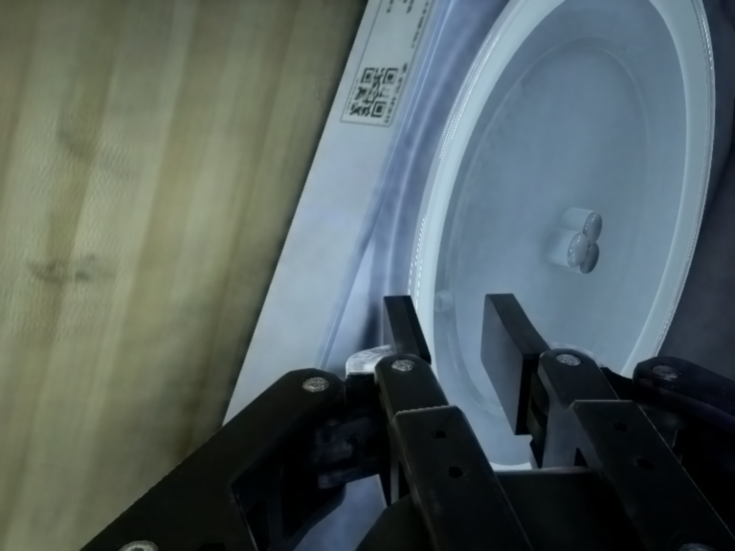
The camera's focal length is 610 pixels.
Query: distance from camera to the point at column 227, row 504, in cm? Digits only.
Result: 8.9
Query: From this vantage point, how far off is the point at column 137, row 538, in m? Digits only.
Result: 0.083
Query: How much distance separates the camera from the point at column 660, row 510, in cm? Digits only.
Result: 8.1
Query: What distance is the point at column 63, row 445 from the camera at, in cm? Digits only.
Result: 17.7
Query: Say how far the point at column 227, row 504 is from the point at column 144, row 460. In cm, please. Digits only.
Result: 12.3
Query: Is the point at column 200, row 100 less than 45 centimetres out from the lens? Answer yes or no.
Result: Yes
